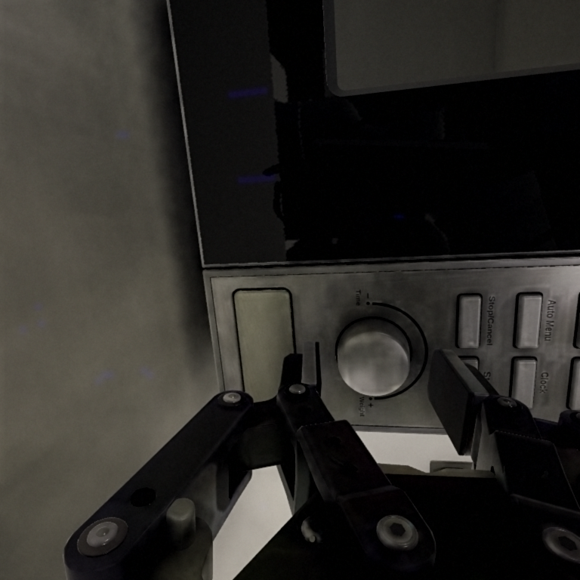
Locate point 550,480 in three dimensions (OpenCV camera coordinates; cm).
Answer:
(5.1, 3.7, 7.9)

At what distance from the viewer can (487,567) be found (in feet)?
0.221

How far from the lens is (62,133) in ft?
0.395

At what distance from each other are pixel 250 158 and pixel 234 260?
43mm

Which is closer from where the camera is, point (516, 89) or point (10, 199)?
point (10, 199)

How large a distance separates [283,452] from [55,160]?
0.350 ft

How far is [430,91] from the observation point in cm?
14.5

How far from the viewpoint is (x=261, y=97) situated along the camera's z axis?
156 mm

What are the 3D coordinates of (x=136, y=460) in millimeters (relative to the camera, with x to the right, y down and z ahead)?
(-58, 64, 153)

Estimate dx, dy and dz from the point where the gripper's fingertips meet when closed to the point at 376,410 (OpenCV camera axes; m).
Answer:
(0.005, 0.023, 0.018)

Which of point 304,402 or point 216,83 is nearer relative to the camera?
point 304,402

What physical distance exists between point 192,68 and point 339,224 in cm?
8.3

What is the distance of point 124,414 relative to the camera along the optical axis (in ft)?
0.482

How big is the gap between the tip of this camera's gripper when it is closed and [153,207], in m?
0.113

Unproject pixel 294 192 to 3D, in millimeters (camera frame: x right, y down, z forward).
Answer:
(2, -39, 163)

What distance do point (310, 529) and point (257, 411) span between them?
0.154 feet

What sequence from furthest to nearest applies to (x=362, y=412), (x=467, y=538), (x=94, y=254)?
(x=362, y=412), (x=94, y=254), (x=467, y=538)

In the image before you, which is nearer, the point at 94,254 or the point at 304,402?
the point at 304,402

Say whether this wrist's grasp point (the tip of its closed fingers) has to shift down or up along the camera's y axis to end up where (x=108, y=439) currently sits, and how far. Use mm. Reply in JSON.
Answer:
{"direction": "down", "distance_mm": 20}

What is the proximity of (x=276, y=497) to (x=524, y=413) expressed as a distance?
31.1 cm

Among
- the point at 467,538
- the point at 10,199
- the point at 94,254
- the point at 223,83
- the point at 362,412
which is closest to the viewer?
the point at 467,538

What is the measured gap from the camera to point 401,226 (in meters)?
0.159

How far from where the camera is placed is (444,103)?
0.145 metres

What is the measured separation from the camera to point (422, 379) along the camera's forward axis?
175 millimetres

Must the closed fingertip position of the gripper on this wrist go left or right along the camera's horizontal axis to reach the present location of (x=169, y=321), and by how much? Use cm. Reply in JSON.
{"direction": "left", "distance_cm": 8.8}

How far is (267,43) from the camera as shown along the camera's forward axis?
15.0 cm

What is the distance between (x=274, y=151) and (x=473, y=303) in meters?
0.099
